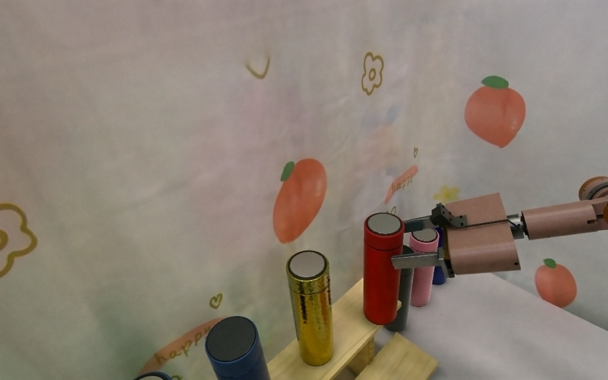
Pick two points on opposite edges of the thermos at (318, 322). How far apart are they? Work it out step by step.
True size ≈ 6.1 cm
Opposite edges: (295, 325), (332, 321)
Size in pixels = √((332 − 295)² + (325 − 321)²) = 37 px
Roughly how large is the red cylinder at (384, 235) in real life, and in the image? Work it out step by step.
True size ≈ 6.7 cm
Opposite edges: (384, 212), (384, 251)
Size in pixels = 251 − 212 = 39 px
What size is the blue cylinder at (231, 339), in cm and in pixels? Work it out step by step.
True size ≈ 6.9 cm
Opposite edges: (224, 318), (242, 373)
Size in pixels = √((242 − 224)² + (373 − 318)²) = 58 px
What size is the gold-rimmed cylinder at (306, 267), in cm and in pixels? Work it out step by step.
True size ≈ 7.0 cm
Opposite edges: (304, 250), (311, 294)
Size in pixels = √((311 − 304)² + (294 − 250)²) = 45 px
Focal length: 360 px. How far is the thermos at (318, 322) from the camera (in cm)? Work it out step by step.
Distance = focal length × true size ÷ size in pixels = 360 × 6.1 ÷ 37 = 59.4 cm
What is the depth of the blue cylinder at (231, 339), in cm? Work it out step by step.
Distance = focal length × true size ÷ size in pixels = 360 × 6.9 ÷ 58 = 42.8 cm
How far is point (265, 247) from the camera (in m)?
0.584
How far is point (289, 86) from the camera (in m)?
0.519
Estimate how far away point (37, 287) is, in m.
0.365
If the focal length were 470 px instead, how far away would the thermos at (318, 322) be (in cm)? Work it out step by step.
Distance = focal length × true size ÷ size in pixels = 470 × 6.1 ÷ 37 = 77.5 cm
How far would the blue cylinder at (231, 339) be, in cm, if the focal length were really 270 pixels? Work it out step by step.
Distance = focal length × true size ÷ size in pixels = 270 × 6.9 ÷ 58 = 32.1 cm
